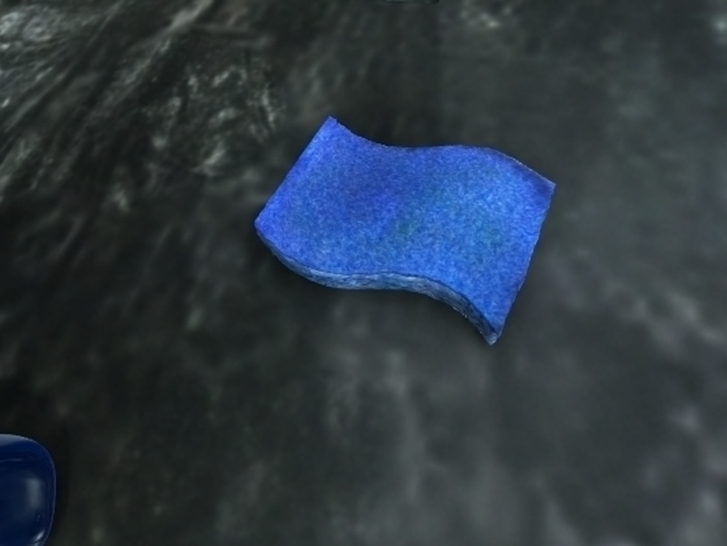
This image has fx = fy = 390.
1. Guess how far the blue sponge at (330, 228) is from the lens.
Options: 36 centimetres | 11 centimetres | 16 centimetres | 24 centimetres
16 centimetres
2. how far between the blue sponge at (330, 228) and point (502, 225)
Options: 2 centimetres | 7 centimetres | 1 centimetre | 3 centimetres
7 centimetres
3. From where this photo was taken, how far away is point (433, 204)?
Options: 16 centimetres | 34 centimetres | 72 centimetres | 8 centimetres
16 centimetres
4. Next, the distance between point (182, 347) and point (431, 219).
Options: 27 centimetres | 18 centimetres | 12 centimetres | 8 centimetres
12 centimetres
5. Determine the distance from point (216, 423) to point (433, 204).
Options: 22 centimetres | 13 centimetres
13 centimetres
